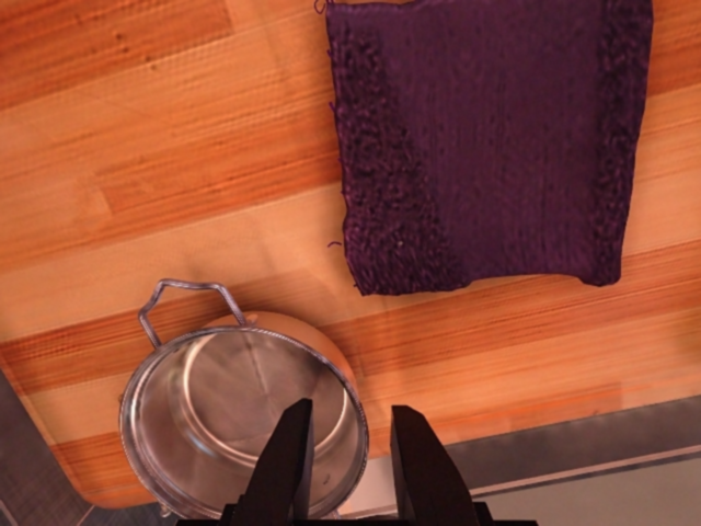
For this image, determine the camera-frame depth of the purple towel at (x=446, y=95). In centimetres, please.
10 centimetres

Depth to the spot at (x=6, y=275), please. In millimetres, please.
137 millimetres

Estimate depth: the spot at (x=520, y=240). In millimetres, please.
115 millimetres

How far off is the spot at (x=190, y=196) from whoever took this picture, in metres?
0.13 metres

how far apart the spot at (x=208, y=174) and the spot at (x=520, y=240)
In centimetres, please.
12 centimetres

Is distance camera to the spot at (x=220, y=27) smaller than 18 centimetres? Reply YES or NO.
YES

